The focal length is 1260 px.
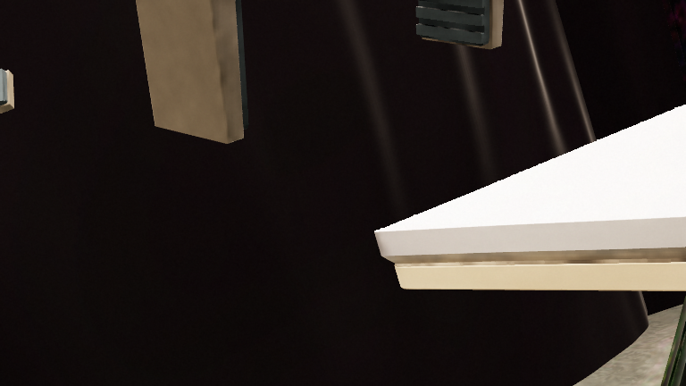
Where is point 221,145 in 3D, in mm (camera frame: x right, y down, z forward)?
(-168, -66, 1753)

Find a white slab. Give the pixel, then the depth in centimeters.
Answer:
(622, 202), 80.3 centimeters

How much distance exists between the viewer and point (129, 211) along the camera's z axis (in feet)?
5.556

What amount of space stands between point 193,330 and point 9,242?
11.09 inches

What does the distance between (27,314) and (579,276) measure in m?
0.959

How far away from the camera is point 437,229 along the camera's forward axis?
2.934 feet

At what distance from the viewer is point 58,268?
162.9 cm

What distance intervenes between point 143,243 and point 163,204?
0.060m

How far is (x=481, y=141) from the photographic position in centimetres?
203.1

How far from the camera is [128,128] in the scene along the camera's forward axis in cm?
169.4

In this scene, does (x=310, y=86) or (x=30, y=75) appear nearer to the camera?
(x=30, y=75)

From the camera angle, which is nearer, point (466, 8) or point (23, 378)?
point (466, 8)

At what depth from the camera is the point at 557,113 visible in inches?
87.02

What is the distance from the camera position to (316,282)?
6.013 feet

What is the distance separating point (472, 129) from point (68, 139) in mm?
665

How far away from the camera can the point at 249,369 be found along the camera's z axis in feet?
5.742

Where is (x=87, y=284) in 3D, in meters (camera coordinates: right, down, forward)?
(-0.333, 0.119, 1.651)

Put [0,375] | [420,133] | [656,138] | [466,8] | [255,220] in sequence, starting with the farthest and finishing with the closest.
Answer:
[420,133]
[255,220]
[0,375]
[656,138]
[466,8]
